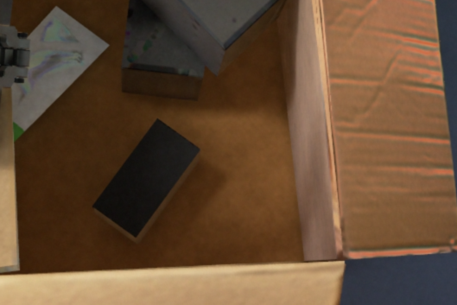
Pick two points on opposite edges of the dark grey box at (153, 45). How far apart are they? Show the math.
Actual size: about 5.6 cm
Opposite edges: (124, 42), (190, 50)
Apparent size = sqrt((190 - 124)^2 + (50 - 42)^2) = 66 px
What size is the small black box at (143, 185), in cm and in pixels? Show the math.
Actual size: about 9.7 cm
Opposite edges: (113, 227), (181, 134)
Apparent size = sqrt((181 - 113)^2 + (227 - 134)^2) = 115 px
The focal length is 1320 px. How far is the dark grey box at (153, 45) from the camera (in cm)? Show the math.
Distance = focal length * actual size / apparent size = 1320 * 5.6 / 66 = 112.0 cm
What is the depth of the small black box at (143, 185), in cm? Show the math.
Distance = focal length * actual size / apparent size = 1320 * 9.7 / 115 = 111.3 cm
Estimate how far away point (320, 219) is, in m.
1.021
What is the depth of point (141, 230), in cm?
111.9
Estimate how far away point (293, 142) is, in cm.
118.8
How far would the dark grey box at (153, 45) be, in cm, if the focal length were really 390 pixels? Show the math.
Distance = focal length * actual size / apparent size = 390 * 5.6 / 66 = 33.1 cm
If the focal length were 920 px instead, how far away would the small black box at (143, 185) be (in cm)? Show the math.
Distance = focal length * actual size / apparent size = 920 * 9.7 / 115 = 77.6 cm
